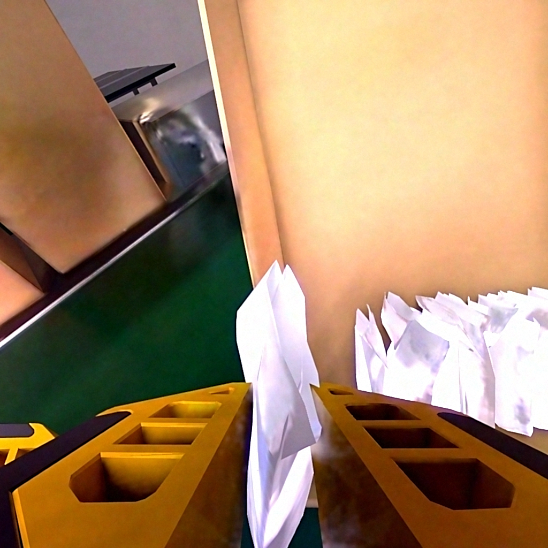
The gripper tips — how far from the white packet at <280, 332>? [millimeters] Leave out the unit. 24
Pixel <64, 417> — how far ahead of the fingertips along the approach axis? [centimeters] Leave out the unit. 24.0
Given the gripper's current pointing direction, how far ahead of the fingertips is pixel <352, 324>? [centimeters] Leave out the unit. 18.2
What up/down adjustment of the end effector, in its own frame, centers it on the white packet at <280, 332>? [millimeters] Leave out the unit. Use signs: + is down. -11
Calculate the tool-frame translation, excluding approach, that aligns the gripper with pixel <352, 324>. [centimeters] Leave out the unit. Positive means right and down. [7.3, 5.6]
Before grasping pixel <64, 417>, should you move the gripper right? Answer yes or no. no
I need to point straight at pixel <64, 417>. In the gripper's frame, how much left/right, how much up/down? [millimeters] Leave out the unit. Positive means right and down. [-264, 205]
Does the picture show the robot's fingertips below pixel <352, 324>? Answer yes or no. yes
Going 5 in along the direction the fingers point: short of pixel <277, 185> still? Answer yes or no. yes
